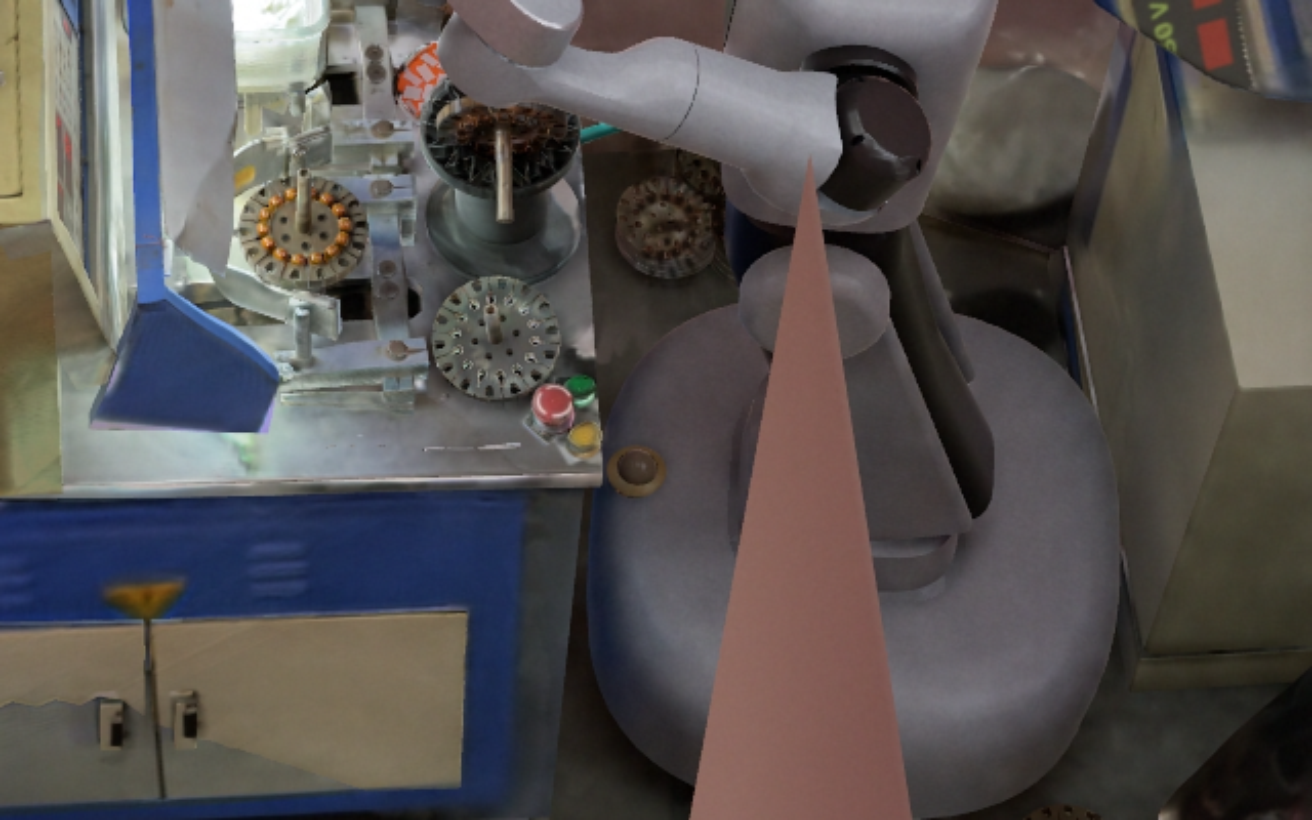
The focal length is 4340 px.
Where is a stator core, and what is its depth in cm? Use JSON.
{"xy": [661, 244], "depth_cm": 505.7}
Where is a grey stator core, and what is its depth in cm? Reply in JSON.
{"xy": [495, 331], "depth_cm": 399.2}
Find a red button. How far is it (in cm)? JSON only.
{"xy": [552, 413], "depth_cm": 399.6}
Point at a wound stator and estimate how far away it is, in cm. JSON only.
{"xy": [341, 238], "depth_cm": 396.1}
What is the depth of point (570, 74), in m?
3.58
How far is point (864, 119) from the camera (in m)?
3.69
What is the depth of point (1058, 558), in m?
4.58
